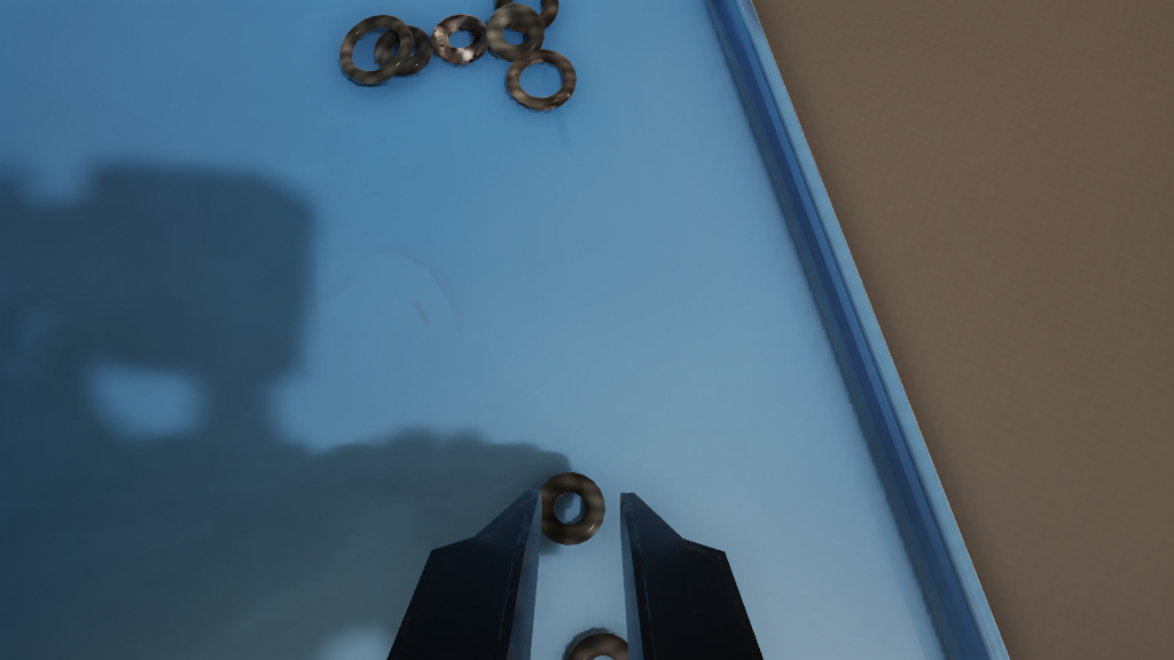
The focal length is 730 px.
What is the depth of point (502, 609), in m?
0.084
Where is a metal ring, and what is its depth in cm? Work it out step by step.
Pixel: (574, 484)
Endpoints: (570, 472), (574, 544)
Span in the image = √((574 − 570)² + (544 − 472)²) = 72 px
Physical span ≈ 1.4 cm
Depth = focal length × physical span ÷ span in the image = 730 × 1.4 ÷ 72 = 14.2 cm
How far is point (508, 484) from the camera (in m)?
0.154
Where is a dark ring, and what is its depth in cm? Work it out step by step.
Pixel: (532, 57)
Endpoints: (506, 80), (576, 80)
Span in the image = 576 − 506 = 70 px
Physical span ≈ 1.7 cm
Depth = focal length × physical span ÷ span in the image = 730 × 1.7 ÷ 70 = 17.7 cm
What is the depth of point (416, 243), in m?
0.171
